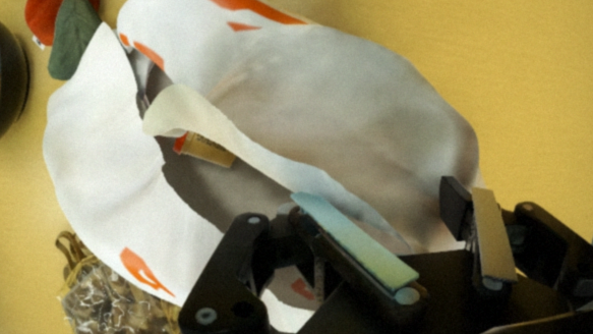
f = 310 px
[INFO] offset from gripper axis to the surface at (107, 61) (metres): left by 0.206; up by 0.079
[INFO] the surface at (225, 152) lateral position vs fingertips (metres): left by 0.112
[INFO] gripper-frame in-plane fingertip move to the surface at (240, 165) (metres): left by 0.109; down by 0.034
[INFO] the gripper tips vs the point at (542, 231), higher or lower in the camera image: higher
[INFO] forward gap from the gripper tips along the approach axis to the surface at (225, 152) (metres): 0.091
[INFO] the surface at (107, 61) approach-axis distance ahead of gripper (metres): 0.069
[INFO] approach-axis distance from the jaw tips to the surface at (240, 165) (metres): 0.124
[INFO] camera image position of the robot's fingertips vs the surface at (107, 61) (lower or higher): lower
